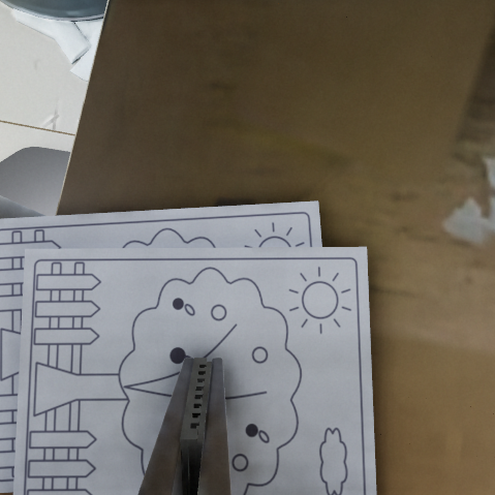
> To aim at the surface at (32, 269), where should the TCP go, across and up or down?
1: right: 6.1 cm; down: 3.4 cm 2: left: 6.1 cm; down: 3.4 cm 3: right: 6.1 cm; up: 3.4 cm 4: left: 6.1 cm; up: 3.4 cm
4: left: 6.1 cm; up: 3.4 cm
> Which way should I jog the tool to line it up with the surface at (156, 210), left or right?
1: left 2: right
1: left
> What move in the plane normal to the approach direction makes the tool tip face the surface at (231, 215) head-on?
1: right: 0.9 cm; down: 5.1 cm 2: right: 0.9 cm; up: 5.1 cm
2: right: 0.9 cm; up: 5.1 cm
> Could you estimate how far the surface at (32, 269) is from the camera?
1: 15.8 cm 2: 30.3 cm 3: 4.3 cm 4: 8.2 cm
1: 15.8 cm
> What forward advance puts the fingertips level with the surface at (156, 210)?
1: 11.6 cm 2: 6.1 cm 3: 3.2 cm
3: 3.2 cm
> how far forward must the claw go to be level with the surface at (231, 215)
1: 1.7 cm 2: 3.1 cm 3: 0.5 cm 4: 0.9 cm
2: 3.1 cm
